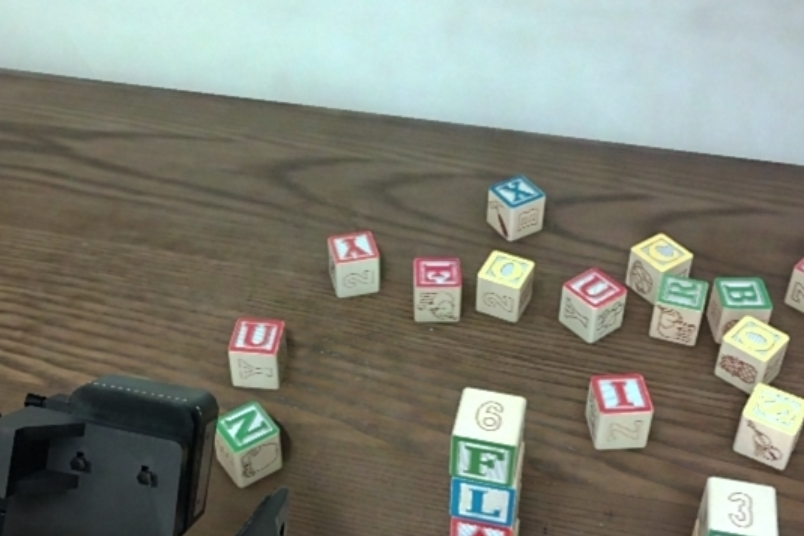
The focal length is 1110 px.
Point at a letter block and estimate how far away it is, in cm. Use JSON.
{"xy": [435, 290], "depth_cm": 71.0}
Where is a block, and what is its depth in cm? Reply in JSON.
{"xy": [743, 358], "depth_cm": 66.3}
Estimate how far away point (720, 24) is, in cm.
80.6
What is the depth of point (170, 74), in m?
0.96
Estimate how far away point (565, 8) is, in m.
0.83
